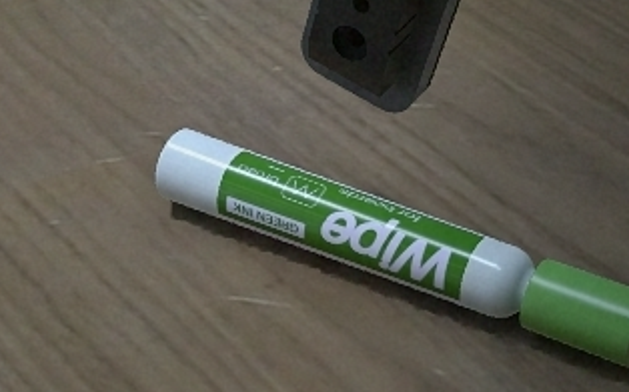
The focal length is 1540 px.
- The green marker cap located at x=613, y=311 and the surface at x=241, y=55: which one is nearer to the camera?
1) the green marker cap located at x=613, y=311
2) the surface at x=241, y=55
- 1
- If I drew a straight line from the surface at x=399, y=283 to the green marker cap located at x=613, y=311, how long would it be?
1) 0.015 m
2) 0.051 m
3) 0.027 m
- 2
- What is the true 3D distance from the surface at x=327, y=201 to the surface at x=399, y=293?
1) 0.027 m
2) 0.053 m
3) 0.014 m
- 1
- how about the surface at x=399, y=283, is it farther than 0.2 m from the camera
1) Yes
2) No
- 1
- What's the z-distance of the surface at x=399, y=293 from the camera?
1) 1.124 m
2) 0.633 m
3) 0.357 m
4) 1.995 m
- 3
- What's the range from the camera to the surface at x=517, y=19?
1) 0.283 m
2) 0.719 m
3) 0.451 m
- 3
